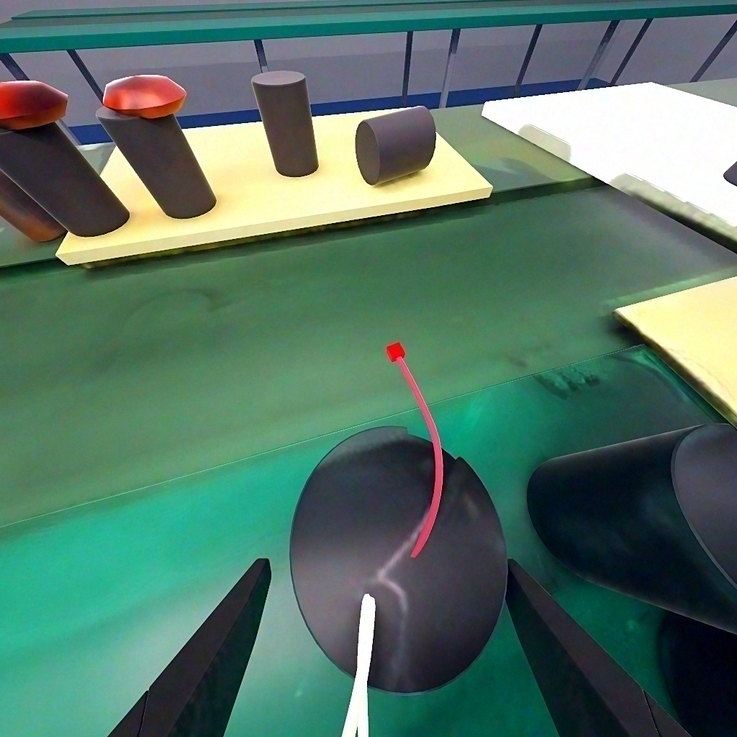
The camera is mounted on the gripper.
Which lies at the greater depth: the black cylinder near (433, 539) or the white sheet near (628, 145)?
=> The white sheet.
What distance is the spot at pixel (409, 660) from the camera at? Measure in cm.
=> 6.8 centimeters.
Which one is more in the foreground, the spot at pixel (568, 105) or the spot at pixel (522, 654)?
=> The spot at pixel (522, 654).
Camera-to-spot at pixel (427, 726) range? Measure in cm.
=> 12.4 centimeters.
